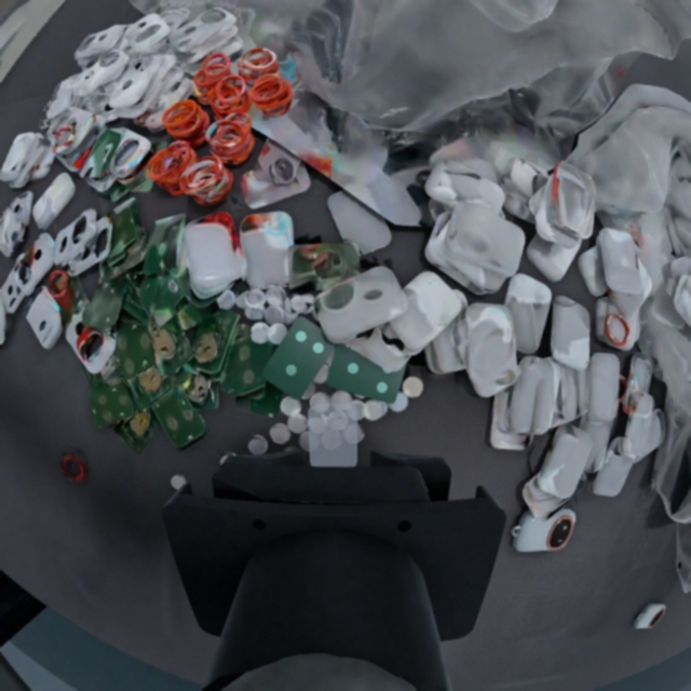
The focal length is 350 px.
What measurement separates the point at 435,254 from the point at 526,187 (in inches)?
3.75

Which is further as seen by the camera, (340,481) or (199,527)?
(340,481)

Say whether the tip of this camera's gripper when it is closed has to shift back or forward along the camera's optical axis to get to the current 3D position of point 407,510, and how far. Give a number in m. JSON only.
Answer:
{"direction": "back", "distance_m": 0.103}

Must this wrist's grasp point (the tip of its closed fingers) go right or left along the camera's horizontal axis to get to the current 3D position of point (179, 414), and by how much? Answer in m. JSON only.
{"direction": "left", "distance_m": 0.110}

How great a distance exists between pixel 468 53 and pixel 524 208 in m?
0.118

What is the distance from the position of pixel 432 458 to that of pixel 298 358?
121mm

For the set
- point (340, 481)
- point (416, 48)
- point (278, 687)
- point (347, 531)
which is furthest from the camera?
point (416, 48)

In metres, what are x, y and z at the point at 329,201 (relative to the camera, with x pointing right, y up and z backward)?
(-0.010, 0.096, -0.220)

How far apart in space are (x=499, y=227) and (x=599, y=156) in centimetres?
11.4

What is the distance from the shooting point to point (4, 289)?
0.214m

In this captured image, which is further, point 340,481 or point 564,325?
point 564,325

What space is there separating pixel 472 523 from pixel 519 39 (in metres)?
0.226

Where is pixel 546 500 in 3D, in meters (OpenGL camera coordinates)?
(0.151, -0.116, -0.214)

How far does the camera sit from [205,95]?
8.17 inches

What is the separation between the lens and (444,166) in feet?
0.680

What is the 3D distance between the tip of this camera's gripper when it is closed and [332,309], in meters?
0.089

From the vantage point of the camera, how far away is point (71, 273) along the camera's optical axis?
0.214 m

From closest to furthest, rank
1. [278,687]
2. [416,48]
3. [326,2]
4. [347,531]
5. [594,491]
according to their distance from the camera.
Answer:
1. [278,687]
2. [347,531]
3. [416,48]
4. [326,2]
5. [594,491]

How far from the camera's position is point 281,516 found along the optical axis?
8.6 cm

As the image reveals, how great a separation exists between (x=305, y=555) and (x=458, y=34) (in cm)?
27.4

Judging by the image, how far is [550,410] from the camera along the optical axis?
211mm

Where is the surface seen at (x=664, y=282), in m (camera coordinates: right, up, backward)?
(0.283, 0.056, -0.215)

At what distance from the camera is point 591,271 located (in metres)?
0.220

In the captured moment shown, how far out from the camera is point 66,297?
0.720 ft

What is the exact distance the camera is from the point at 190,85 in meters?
0.209

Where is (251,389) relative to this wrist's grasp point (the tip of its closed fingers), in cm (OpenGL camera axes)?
(-5.7, 3.7, -2.8)

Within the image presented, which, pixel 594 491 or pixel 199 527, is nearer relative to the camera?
pixel 199 527
